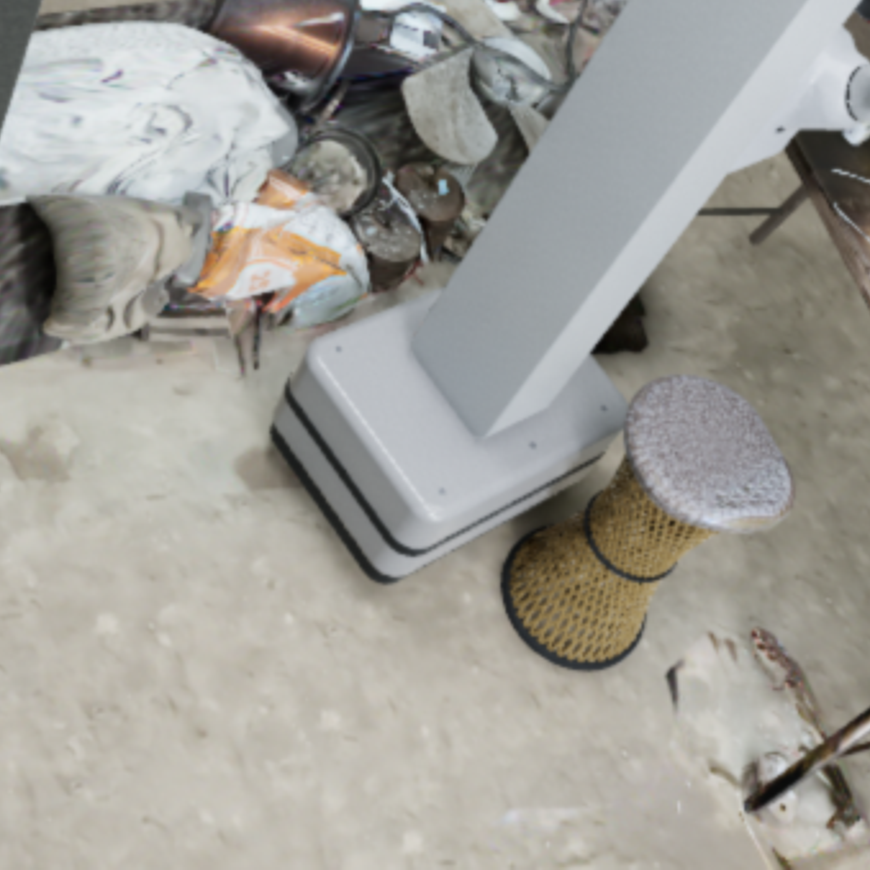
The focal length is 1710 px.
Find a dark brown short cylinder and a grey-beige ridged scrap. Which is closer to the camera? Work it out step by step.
Dark brown short cylinder: at (432, 201), depth ≈ 343.7 cm
Grey-beige ridged scrap: at (134, 242), depth ≈ 283.0 cm
Comparison: 283.0 < 343.7
Answer: grey-beige ridged scrap
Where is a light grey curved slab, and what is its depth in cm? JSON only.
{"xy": [437, 114], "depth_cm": 334.5}
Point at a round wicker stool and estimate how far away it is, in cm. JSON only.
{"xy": [681, 483], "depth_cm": 272.9}
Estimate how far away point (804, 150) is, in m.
2.90
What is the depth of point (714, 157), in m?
2.46
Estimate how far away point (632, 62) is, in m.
2.43
